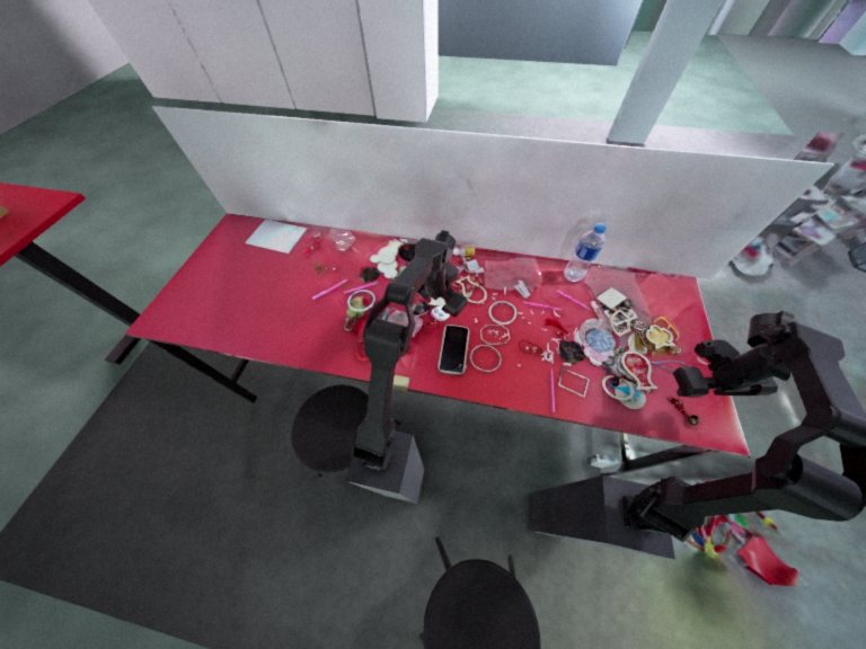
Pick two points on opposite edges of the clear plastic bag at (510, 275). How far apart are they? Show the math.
True size ≈ 19.4 cm
Opposite edges: (485, 278), (541, 273)
Size in the image = √((541 - 485)² + (278 - 273)²) = 56 px
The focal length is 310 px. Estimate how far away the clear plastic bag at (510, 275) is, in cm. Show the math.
Distance = focal length · true size / size in the image = 310 · 19.4 / 56 = 107.4 cm
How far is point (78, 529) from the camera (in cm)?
132.7
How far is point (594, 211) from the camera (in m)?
0.942
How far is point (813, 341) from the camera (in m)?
0.487
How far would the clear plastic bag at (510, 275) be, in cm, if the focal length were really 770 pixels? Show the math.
Distance = focal length · true size / size in the image = 770 · 19.4 / 56 = 266.7 cm
